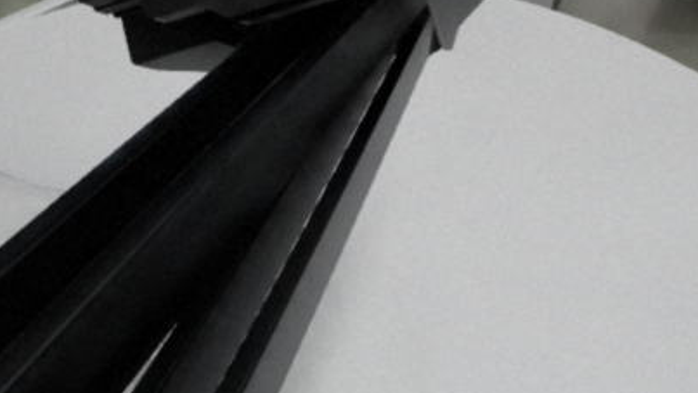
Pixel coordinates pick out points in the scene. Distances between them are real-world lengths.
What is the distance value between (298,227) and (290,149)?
0.030m

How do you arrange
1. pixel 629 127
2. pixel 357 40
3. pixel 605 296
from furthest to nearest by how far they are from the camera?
pixel 629 127 > pixel 605 296 > pixel 357 40

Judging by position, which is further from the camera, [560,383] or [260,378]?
[560,383]

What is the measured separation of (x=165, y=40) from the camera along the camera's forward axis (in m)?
0.121

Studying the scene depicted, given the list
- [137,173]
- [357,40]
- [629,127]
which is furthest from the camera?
[629,127]

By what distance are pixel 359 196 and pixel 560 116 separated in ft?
1.355

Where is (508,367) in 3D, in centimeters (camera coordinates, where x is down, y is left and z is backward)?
(10.5, -9.8, -33.2)

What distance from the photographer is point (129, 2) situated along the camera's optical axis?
10.8 cm

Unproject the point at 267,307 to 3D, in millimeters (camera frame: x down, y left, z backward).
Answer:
(21, 15, -108)

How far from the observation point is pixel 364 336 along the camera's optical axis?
34.5 centimetres

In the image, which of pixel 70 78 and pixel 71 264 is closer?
pixel 71 264

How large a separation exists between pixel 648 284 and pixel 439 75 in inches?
10.99

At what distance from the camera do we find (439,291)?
1.208 feet

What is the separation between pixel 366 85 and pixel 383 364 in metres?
0.207

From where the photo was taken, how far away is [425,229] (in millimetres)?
405

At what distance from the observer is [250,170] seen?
0.359 ft

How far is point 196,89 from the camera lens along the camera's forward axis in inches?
4.36

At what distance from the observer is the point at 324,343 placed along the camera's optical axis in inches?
13.47

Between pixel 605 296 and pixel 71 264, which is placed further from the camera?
pixel 605 296

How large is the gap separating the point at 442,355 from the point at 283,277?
0.249 m

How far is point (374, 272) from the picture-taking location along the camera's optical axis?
1.239 ft

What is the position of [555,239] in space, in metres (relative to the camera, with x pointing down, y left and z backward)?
(0.033, -0.156, -0.401)

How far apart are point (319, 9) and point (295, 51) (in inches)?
0.56
